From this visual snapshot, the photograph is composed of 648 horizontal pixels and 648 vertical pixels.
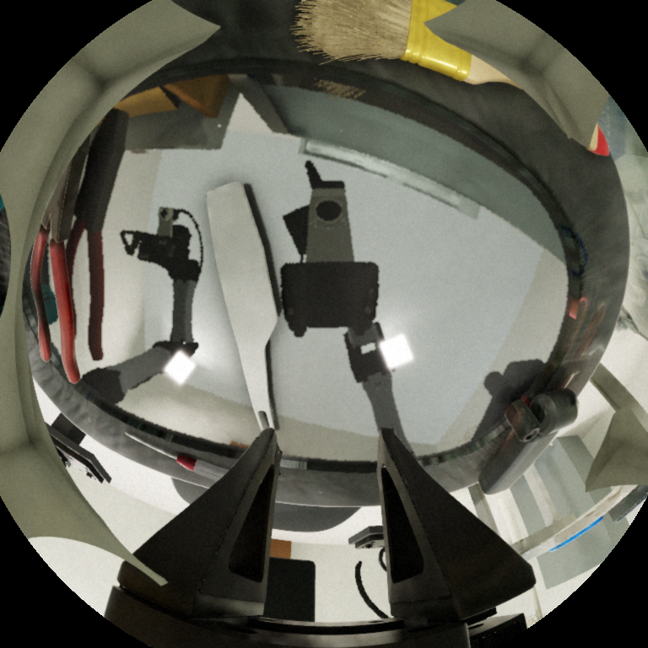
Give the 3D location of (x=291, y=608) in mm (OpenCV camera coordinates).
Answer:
(-90, 792, 372)

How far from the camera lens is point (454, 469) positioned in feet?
0.649

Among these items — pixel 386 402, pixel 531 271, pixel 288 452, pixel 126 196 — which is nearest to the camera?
pixel 126 196

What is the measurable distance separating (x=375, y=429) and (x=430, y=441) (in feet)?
0.183

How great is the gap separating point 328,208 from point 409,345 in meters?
0.083

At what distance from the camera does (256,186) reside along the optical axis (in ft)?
0.311

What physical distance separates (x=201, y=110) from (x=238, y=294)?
0.091 meters

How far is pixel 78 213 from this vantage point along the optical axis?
0.295 ft

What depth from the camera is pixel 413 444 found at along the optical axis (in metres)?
0.180

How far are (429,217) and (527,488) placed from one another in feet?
6.470

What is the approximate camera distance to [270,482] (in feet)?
0.264

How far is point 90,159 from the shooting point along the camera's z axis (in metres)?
0.076

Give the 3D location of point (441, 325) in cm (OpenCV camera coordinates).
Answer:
(6.4, 0.1, 12.7)

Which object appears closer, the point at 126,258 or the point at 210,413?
the point at 126,258

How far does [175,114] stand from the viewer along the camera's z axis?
74mm

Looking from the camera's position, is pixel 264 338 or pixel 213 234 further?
pixel 264 338

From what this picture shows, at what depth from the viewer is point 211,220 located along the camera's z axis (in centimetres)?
9.4

